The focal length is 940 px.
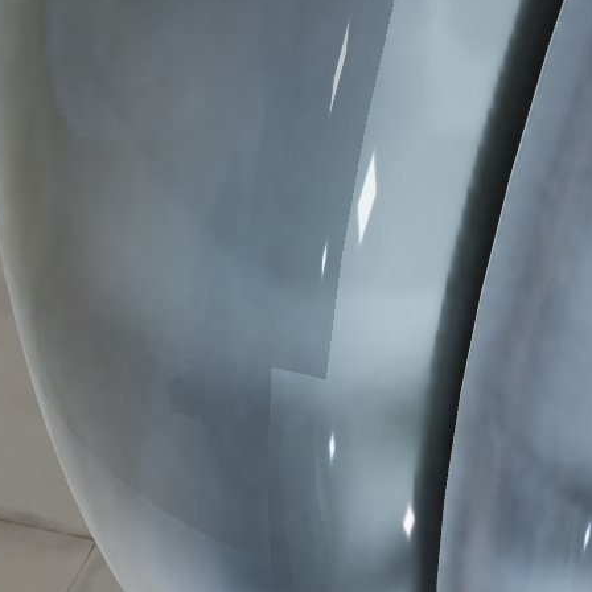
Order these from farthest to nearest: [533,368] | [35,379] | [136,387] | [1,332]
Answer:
[1,332] > [35,379] > [136,387] > [533,368]

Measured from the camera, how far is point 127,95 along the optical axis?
0.375ft

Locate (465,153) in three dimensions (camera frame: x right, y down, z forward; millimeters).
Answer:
(19, -16, 105)

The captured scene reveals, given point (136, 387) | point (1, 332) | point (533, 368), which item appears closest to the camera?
point (533, 368)

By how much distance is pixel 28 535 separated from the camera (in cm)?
66.2

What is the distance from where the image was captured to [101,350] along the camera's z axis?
0.426ft

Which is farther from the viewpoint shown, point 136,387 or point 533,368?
point 136,387

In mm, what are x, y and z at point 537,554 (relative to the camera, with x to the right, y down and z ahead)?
(28, 30, 106)

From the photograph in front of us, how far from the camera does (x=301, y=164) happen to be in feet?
0.333

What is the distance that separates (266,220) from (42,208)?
0.144ft

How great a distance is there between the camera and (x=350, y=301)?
107mm

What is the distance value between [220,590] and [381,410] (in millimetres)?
41

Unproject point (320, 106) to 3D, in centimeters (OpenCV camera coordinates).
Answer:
(0.3, -2.0, 9.9)

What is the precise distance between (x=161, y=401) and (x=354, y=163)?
43 mm

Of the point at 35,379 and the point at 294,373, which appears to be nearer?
the point at 294,373

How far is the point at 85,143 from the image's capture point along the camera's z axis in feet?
0.399

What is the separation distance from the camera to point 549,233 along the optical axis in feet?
0.316

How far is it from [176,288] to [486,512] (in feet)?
0.150

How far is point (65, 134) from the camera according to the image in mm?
125

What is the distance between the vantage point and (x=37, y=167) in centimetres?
13.4

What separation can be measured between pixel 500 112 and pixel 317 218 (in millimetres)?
24
